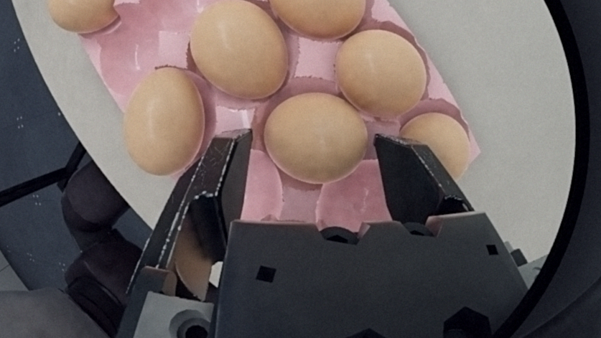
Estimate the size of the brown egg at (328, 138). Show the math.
Real span ≈ 4.3 cm
Endpoints: (264, 138), (367, 138)
Span in the image = 367 - 264 = 103 px
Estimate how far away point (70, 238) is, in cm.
104.1
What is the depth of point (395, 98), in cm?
9.6
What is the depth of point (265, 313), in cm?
1.8
